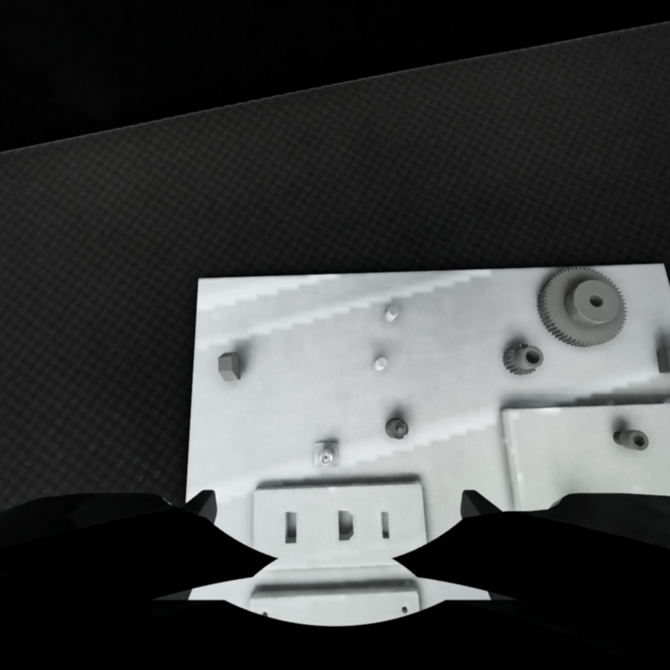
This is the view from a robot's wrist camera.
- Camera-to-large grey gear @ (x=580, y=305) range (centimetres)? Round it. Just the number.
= 24
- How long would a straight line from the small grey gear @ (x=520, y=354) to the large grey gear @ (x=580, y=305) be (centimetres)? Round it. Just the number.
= 6
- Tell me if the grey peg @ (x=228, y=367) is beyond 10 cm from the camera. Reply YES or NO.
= YES
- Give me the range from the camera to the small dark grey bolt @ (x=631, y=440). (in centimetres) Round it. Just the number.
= 22
